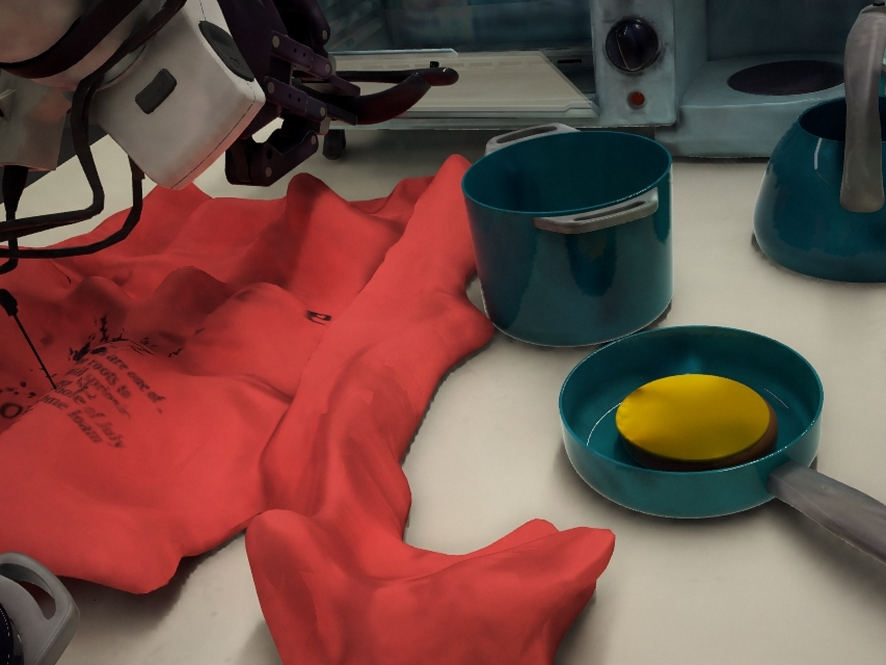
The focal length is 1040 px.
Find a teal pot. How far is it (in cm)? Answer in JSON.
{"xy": [574, 207], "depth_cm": 62.5}
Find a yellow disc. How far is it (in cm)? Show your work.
Pixel: (677, 416)
Opposite edges: (615, 418), (770, 418)
Apparent span = 770 − 615 = 155 px
Real span ≈ 6.7 cm
Depth = focal length × real span ÷ apparent span = 1040 × 6.7 ÷ 155 = 45.0 cm
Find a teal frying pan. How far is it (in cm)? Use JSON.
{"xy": [721, 347], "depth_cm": 49.9}
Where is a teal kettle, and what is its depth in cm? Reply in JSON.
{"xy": [848, 221], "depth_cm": 55.7}
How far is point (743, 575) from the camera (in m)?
0.398
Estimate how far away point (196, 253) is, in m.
0.708
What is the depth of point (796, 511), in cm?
42.4
